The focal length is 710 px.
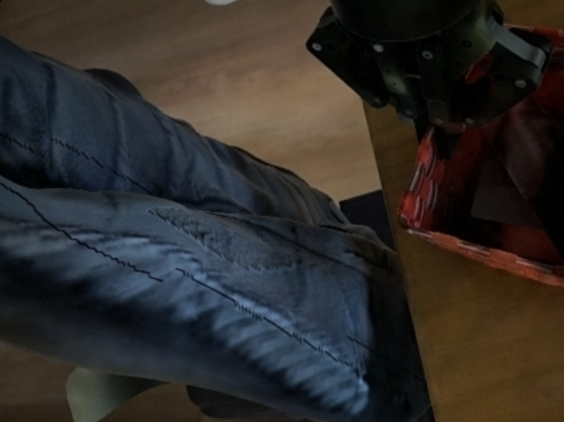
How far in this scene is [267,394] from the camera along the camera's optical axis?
1.412 ft

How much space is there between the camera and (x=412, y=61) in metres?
0.364

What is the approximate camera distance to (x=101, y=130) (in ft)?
1.533

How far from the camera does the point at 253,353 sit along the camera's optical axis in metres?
0.403

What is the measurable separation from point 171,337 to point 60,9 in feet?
6.472

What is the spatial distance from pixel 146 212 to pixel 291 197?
0.329 m

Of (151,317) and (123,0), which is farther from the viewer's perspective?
(123,0)

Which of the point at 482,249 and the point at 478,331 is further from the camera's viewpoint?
the point at 478,331

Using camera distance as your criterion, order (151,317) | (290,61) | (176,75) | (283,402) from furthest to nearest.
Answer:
1. (176,75)
2. (290,61)
3. (283,402)
4. (151,317)

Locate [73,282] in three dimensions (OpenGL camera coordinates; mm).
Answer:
(-97, -33, -333)

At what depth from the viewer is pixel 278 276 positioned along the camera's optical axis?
440 mm

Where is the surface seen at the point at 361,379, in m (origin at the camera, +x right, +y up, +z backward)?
(0.053, -0.113, -0.475)

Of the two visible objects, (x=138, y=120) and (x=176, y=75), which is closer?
(x=138, y=120)

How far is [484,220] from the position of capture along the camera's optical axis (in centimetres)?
45.9

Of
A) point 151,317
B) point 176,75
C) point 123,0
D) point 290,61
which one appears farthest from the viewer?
point 123,0

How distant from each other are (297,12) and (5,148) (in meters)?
1.452

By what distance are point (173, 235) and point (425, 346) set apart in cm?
19.6

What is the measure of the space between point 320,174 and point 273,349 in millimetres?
1213

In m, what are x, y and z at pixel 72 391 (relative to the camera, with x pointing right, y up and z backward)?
(-0.238, -0.205, -0.808)

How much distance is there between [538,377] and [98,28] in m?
1.856

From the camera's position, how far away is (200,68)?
184.3 centimetres

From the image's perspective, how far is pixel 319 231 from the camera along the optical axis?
0.502m

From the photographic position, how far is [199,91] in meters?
1.824
